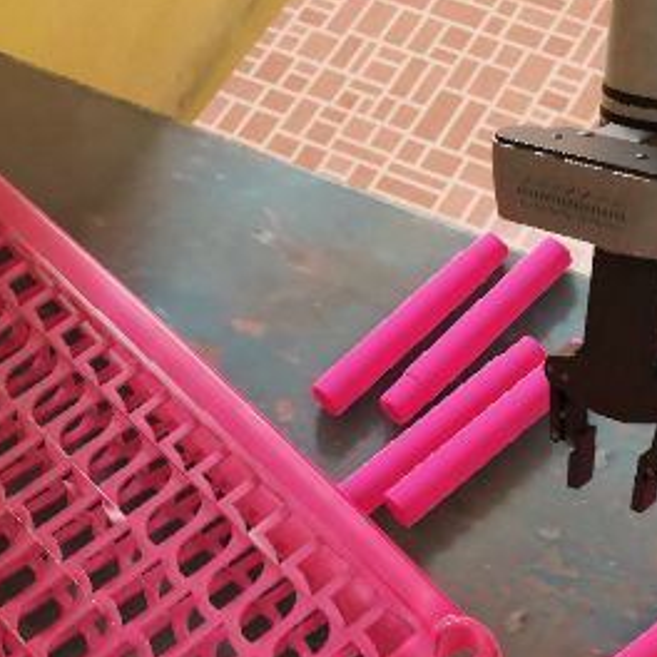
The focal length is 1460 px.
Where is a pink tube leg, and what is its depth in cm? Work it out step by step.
Position in the image: (364, 354)
Opposite edges: (321, 404), (501, 239)
Size in pixels = √((501 - 321)² + (404 - 239)²) = 244 px
True size ≈ 16.8 cm
Distance from the camera = focal length × true size / size in pixels = 1460 × 16.8 / 244 = 100.5 cm
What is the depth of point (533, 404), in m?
0.939
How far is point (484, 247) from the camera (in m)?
1.004
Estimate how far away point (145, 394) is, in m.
0.966
